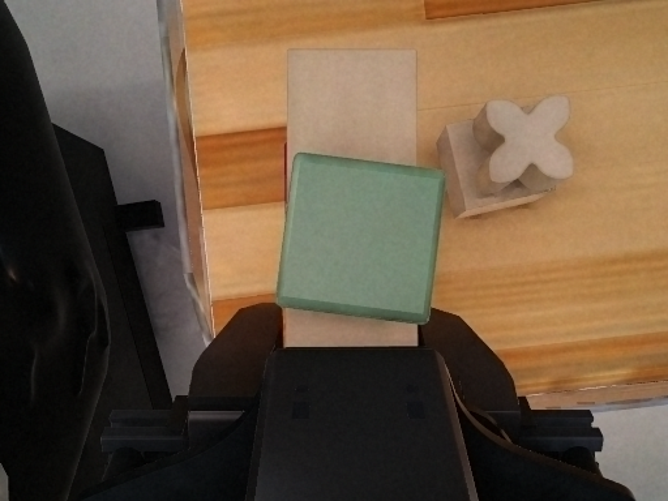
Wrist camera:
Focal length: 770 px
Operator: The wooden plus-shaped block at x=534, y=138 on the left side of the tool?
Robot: no
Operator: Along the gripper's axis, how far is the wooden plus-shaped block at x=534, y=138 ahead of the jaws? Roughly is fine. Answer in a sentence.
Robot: The wooden plus-shaped block at x=534, y=138 lies ahead of the gripper tips, along the gripper axis, by 0.04 m.
